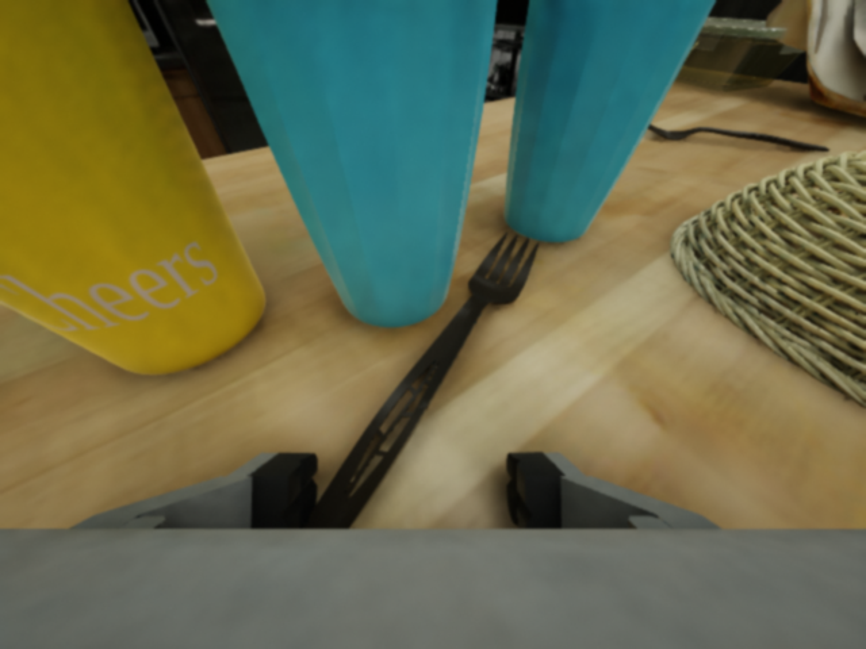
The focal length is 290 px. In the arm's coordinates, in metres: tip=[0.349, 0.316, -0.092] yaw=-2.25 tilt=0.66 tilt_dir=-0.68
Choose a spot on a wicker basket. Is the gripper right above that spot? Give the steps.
Wicker basket: pixel (851, 179)
Where the gripper would land: (413, 479)
Gap right in the image ≈ 0.175 m
Gap up in the image ≈ 0.100 m
Image right, in the arm's axes = (cos(yaw), sin(yaw)) = (cos(-2.25), sin(-2.25)) = (-0.628, -0.778)
Image up, in the arm's axes = (-sin(yaw), cos(yaw)) = (0.778, -0.628)
Move = gap right × image right + gap up × image up = 0.175 × (-0.628, -0.778) + 0.100 × (0.778, -0.628) = (-0.032, -0.199) m
Goal = tip + move = (0.349, 0.316) + (-0.032, -0.199) = (0.317, 0.117) m
Distance to move = √((-0.032)² + (-0.199)²) = 0.202 m
Lined up (within 0.02 m)? 0.202 ≥ 0.02, so no
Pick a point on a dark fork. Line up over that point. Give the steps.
Dark fork: pixel (807, 146)
Where the gripper would land: (413, 479)
Gap right in the image ≈ 0.349 m
Gap up in the image ≈ 0.276 m
Image right, in the arm's axes = (cos(yaw), sin(yaw)) = (cos(-2.25), sin(-2.25)) = (-0.628, -0.778)
Image up, in the arm's axes = (-sin(yaw), cos(yaw)) = (0.778, -0.628)
Move = gap right × image right + gap up × image up = 0.349 × (-0.628, -0.778) + 0.276 × (0.778, -0.628) = (-0.004, -0.445) m
Goal = tip + move = (0.349, 0.316) + (-0.004, -0.445) = (0.345, -0.129) m
Distance to move = √((-0.004)² + (-0.445)²) = 0.445 m
Already lined up (within 0.02 m)? 0.445 ≥ 0.02, so no
